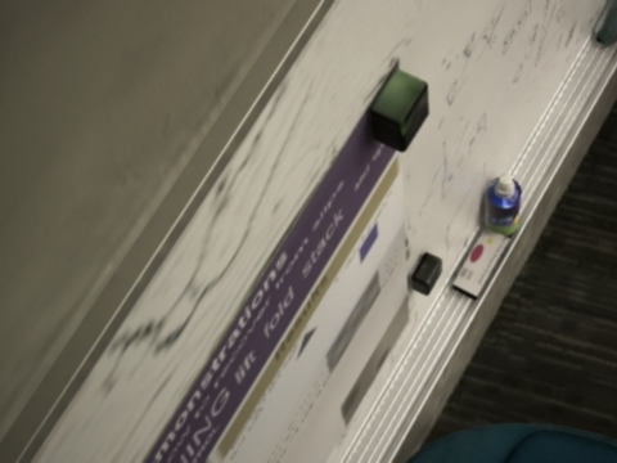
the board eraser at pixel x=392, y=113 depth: 1.5 m
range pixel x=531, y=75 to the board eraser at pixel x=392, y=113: 0.8 m
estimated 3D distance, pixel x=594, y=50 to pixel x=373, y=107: 1.2 m
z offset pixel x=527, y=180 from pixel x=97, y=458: 1.2 m
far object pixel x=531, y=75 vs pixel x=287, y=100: pixel x=531, y=75
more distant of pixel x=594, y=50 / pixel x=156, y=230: pixel x=594, y=50
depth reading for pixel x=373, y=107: 1.5 m
